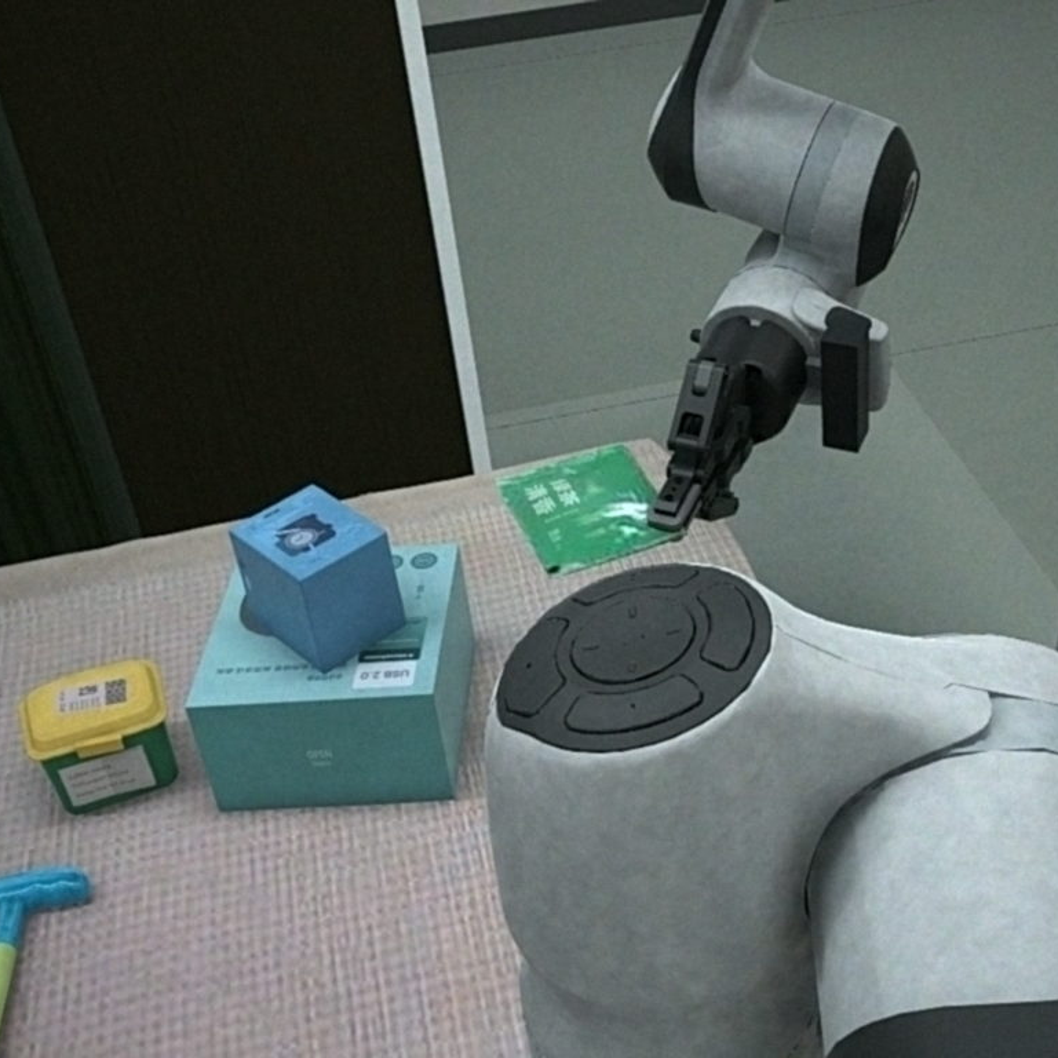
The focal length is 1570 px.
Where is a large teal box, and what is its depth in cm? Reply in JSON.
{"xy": [287, 741], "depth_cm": 102.6}
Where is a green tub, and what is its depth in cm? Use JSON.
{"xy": [109, 728], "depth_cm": 104.3}
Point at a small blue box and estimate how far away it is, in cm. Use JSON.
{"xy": [324, 599], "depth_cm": 99.9}
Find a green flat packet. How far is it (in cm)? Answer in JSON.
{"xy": [571, 509], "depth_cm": 96.8}
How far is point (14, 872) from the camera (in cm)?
103.4
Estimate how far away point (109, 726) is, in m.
1.042
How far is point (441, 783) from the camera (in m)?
1.048
